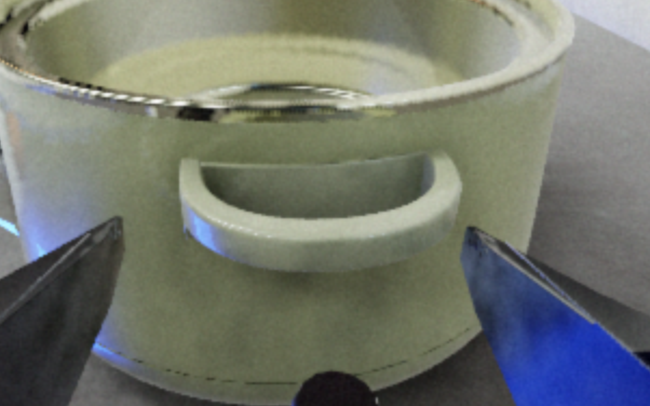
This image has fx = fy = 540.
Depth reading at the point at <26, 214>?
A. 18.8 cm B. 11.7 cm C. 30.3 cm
A
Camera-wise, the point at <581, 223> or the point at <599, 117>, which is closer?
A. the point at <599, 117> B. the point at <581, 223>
B
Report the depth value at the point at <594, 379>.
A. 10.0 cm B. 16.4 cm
A
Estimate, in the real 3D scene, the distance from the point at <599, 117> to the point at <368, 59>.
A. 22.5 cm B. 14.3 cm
A
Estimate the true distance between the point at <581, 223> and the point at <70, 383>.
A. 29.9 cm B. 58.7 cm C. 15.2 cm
A
